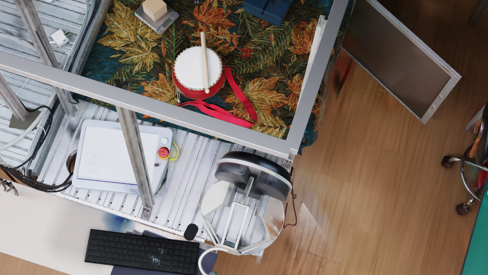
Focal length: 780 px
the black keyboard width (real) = 11cm
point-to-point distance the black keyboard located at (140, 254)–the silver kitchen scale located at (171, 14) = 87cm
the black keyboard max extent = 36cm
